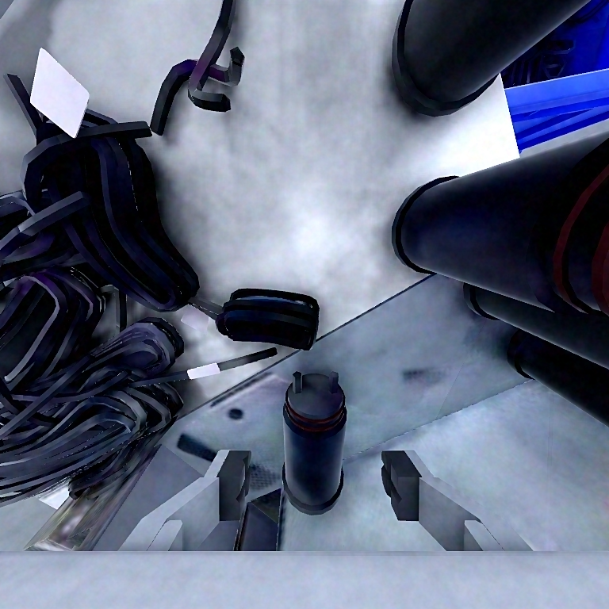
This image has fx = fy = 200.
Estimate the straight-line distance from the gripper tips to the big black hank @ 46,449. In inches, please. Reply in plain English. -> The big black hank @ 46,449 sits 6.6 inches from the gripper's fingertips.
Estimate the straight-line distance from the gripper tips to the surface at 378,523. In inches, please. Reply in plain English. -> The surface at 378,523 sits 3.3 inches from the gripper's fingertips.
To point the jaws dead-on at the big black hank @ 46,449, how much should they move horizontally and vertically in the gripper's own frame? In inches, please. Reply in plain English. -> To center the big black hank @ 46,449 on the tool axis, the gripper moves 6.5 inches left and 0.5 inches down.
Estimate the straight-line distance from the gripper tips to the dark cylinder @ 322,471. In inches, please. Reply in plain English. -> The dark cylinder @ 322,471 sits 1.2 inches from the gripper's fingertips.
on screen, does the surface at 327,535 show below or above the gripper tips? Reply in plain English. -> In the image, the surface at 327,535 is below the gripper tips.
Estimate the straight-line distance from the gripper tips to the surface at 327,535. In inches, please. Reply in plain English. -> The surface at 327,535 sits 3.7 inches from the gripper's fingertips.
